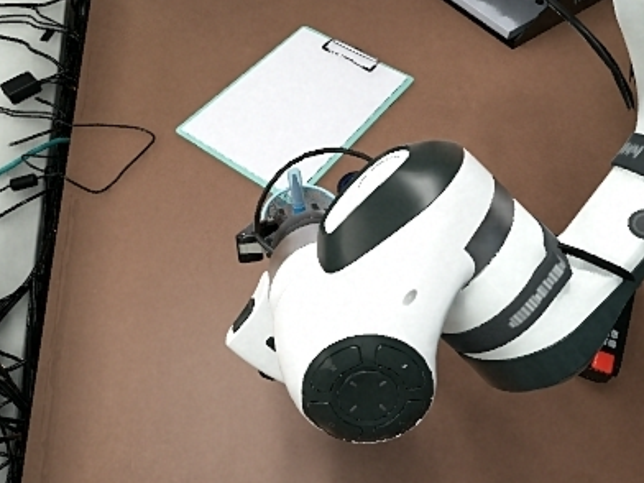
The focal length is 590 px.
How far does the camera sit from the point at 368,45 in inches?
38.44

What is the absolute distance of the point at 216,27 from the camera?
1000 mm

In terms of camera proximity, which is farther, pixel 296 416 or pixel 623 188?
pixel 296 416

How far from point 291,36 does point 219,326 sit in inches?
20.79

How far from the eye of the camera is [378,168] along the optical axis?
37.0 centimetres

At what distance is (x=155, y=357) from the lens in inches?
27.01

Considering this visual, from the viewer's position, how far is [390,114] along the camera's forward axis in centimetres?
89.1

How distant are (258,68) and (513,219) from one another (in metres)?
0.682

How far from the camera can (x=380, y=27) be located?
100.2 centimetres

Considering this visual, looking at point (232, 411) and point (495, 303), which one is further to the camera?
point (232, 411)

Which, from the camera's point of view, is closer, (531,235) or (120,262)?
(531,235)

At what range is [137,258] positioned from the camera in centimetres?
75.4

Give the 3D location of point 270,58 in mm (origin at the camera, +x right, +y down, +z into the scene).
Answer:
(-85, -301, 948)

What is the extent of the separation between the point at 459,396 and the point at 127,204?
484 mm

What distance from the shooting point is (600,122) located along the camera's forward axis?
88.4cm

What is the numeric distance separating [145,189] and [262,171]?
0.162m

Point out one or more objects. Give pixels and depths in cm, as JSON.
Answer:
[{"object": "clipboard", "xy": [263, 102], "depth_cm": 89.4}, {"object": "desk cables", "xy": [20, 91], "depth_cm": 89.5}]

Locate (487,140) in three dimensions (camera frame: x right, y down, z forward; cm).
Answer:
(24.3, -14.9, 86.3)
